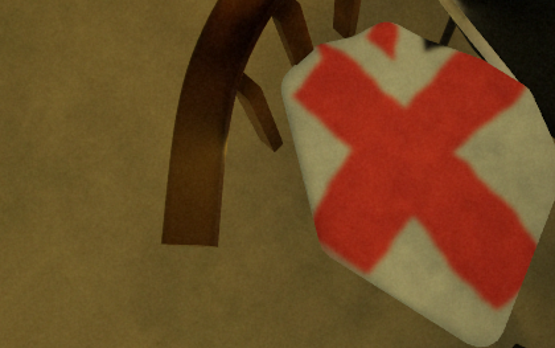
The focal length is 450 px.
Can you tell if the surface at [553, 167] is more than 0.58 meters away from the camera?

No.

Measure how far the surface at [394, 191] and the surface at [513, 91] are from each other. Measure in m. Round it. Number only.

0.17

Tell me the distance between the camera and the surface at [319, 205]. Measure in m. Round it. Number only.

0.45

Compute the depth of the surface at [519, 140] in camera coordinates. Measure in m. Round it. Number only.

0.43

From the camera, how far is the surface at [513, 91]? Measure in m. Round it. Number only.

0.44

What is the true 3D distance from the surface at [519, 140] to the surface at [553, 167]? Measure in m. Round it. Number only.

0.04

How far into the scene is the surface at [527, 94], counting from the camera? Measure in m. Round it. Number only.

0.44

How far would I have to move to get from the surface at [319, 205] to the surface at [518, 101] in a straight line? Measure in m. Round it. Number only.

0.24

